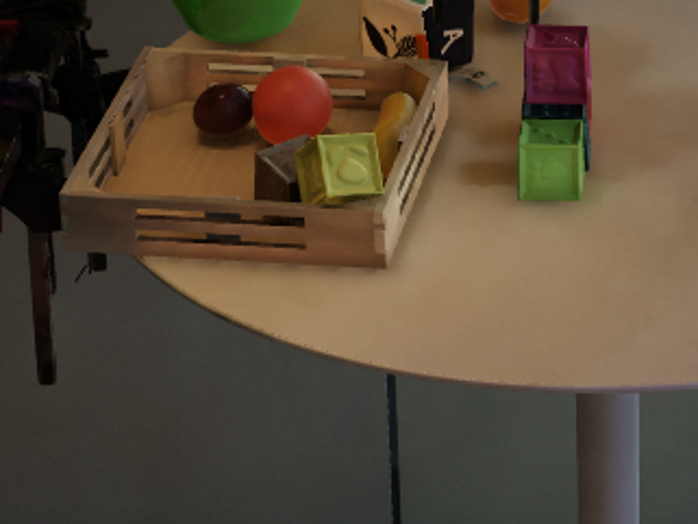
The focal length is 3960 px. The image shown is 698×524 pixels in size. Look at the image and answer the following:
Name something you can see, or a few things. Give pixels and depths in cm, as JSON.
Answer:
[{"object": "dark red fruit", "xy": [229, 103], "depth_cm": 350.6}, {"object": "yellow green block", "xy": [342, 177], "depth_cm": 330.4}, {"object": "magenta block", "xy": [557, 59], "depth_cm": 344.4}, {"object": "round reddish fruit", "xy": [283, 94], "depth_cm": 347.9}]

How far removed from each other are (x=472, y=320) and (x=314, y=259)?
0.17 m

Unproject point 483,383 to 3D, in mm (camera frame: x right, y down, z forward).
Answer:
(107, 97, 3146)

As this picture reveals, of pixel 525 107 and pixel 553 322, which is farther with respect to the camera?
pixel 525 107

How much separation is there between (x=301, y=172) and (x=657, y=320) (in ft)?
1.11

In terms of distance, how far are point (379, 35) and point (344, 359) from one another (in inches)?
21.00

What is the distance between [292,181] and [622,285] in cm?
29.5

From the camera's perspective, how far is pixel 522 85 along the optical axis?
11.895ft

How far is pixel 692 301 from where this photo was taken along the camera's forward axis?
324.9 centimetres

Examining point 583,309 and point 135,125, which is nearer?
point 583,309

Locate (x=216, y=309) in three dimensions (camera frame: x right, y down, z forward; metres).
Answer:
(-0.109, 0.039, 3.269)

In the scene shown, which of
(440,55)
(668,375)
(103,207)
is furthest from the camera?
(440,55)

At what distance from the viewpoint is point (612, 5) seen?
12.388 feet

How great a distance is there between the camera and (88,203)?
10.973 feet

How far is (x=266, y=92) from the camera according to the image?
3.49 m

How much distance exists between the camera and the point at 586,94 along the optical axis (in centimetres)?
345.2

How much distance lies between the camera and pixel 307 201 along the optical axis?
3337 millimetres

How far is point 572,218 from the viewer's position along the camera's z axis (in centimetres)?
338.8
